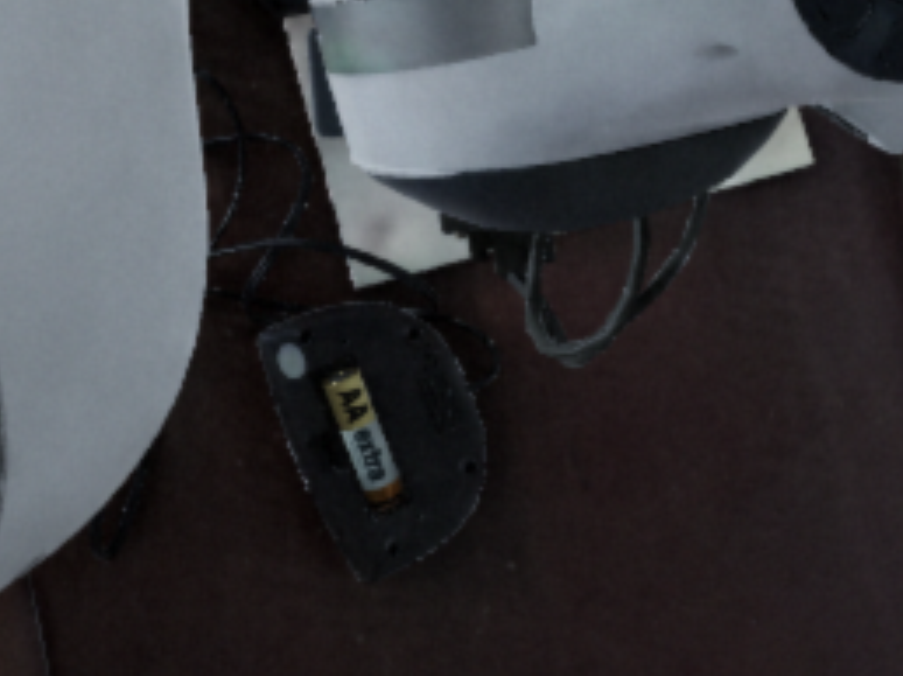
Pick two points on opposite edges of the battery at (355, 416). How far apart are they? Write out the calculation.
Actual span ~ 5.2 cm
Opposite edges: (338, 371), (387, 500)
Span in pixels = sqrt((387 - 338)**2 + (500 - 371)**2) = 138 px
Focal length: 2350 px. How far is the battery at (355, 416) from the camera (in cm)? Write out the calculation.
Distance from the camera = focal length * actual span / span in pixels = 2350 * 5.2 / 138 = 88.6 cm
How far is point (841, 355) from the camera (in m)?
0.942
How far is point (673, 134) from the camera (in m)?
0.582
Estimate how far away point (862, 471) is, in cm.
93.9
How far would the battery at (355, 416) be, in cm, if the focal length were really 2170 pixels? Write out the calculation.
Distance from the camera = focal length * actual span / span in pixels = 2170 * 5.2 / 138 = 81.8 cm
